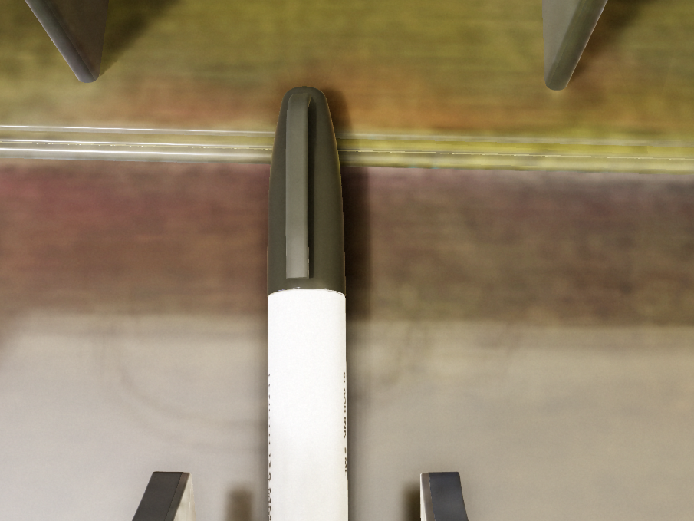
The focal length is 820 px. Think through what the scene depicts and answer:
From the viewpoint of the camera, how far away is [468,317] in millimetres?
201

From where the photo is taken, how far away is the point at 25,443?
195 mm

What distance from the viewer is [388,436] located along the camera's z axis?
0.635 ft

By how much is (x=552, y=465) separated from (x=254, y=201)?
0.10 meters

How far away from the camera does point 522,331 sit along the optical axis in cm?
20.0

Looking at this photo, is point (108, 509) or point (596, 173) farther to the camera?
point (596, 173)

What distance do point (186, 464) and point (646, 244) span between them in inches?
4.95

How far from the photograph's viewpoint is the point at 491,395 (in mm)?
196

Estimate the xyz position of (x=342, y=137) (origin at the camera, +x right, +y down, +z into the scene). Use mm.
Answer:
(-1, -32, 212)

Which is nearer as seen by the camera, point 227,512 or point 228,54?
point 227,512

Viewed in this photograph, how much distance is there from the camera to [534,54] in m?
0.22

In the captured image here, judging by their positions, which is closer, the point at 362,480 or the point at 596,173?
the point at 362,480

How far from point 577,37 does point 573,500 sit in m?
0.11

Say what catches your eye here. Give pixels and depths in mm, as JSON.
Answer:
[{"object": "white marker", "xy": [308, 326], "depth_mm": 182}]

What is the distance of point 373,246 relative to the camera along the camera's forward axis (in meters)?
0.21

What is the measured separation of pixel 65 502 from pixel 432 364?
9.2cm

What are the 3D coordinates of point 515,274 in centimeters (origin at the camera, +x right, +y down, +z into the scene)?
(4.2, 0.3, 20.4)

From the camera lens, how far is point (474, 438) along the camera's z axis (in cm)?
19.3
